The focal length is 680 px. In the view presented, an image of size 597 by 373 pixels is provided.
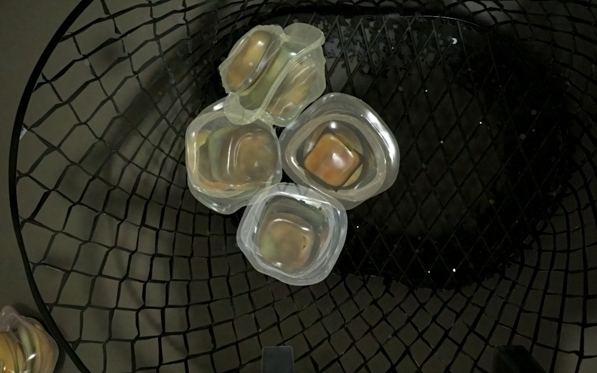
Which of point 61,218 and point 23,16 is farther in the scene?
point 61,218

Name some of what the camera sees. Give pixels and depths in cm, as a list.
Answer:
- black wire basket (538, 72): 26.7 cm
- packaged snack (259, 62): 24.8 cm

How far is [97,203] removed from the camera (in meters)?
0.319

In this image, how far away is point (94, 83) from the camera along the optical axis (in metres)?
0.304

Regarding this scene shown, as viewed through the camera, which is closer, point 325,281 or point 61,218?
point 325,281

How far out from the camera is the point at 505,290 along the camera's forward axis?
0.296 m

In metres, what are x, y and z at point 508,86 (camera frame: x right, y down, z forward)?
(0.084, -0.040, 0.272)

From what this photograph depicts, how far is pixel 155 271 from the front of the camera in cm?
32.3

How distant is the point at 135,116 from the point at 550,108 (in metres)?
0.176

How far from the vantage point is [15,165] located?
199 mm

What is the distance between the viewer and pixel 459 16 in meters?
0.271

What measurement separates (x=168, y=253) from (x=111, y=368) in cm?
7.1

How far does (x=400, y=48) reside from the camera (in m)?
0.276

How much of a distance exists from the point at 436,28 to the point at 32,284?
0.176 m

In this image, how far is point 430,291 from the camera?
0.302 m

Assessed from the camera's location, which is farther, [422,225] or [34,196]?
[34,196]

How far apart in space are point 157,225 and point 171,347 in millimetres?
62

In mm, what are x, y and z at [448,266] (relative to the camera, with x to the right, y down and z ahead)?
(64, 34, 291)
